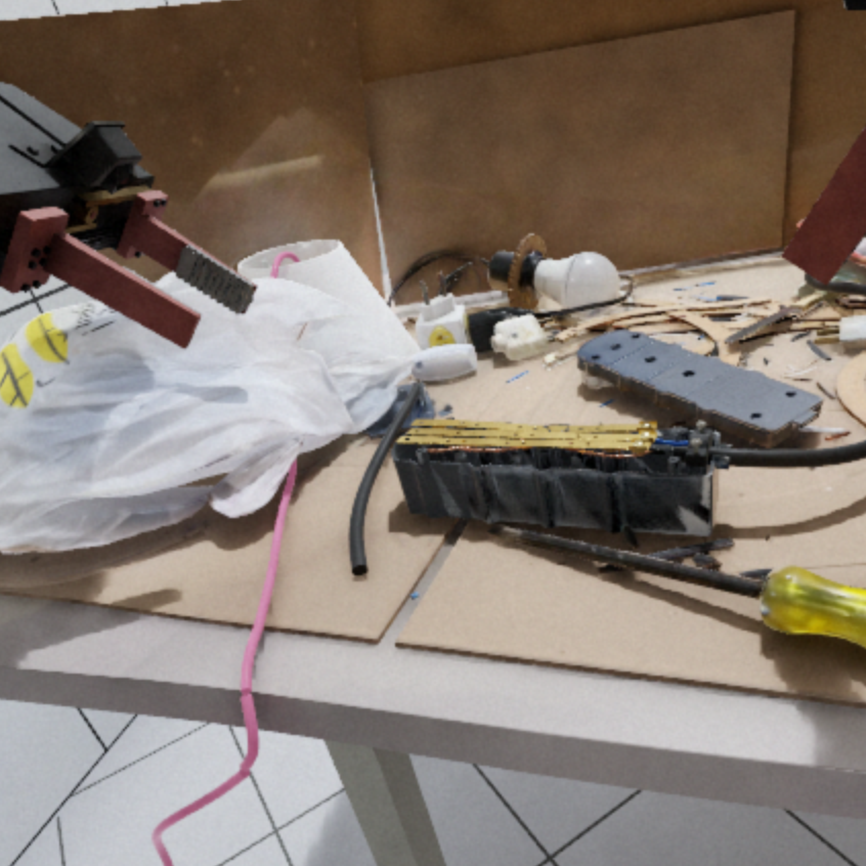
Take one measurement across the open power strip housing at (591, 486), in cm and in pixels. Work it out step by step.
Actual span ~ 16.7 cm
Opposite edges: (399, 482), (718, 490)
Span in pixels = sqrt((718 - 399)**2 + (490 - 482)**2) = 319 px
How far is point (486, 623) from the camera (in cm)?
31.8
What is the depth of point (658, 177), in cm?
69.2
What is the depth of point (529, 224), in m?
0.70
